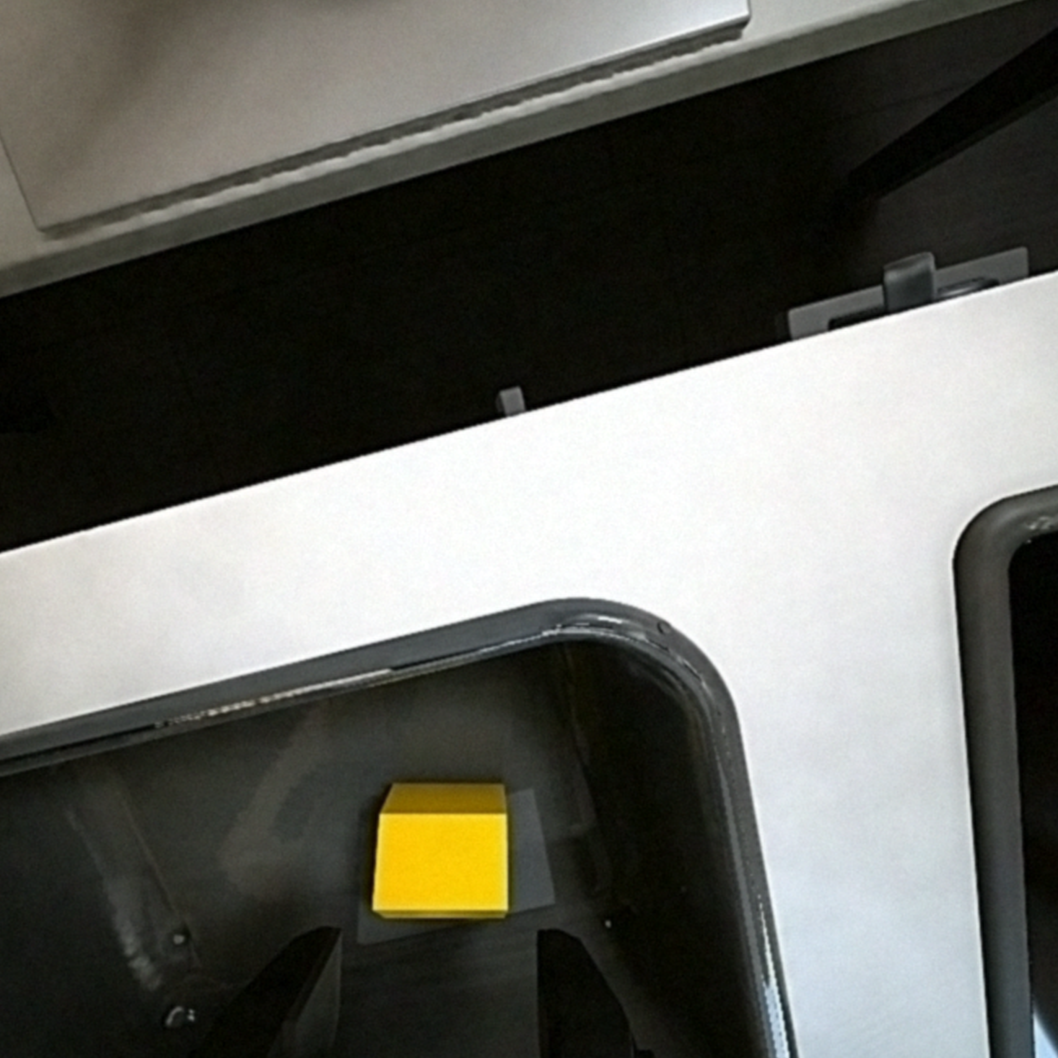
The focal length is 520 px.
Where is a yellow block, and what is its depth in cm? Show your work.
Pixel: (458, 824)
Endpoints: (375, 850), (507, 850)
Size in the image = 507 - 375 = 132 px
Actual size: about 4.1 cm
Depth = focal length * actual size / size in the image = 520 * 4.1 / 132 = 16.2 cm
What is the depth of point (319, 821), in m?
0.194
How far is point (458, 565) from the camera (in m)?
0.111
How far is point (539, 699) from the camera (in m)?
0.185
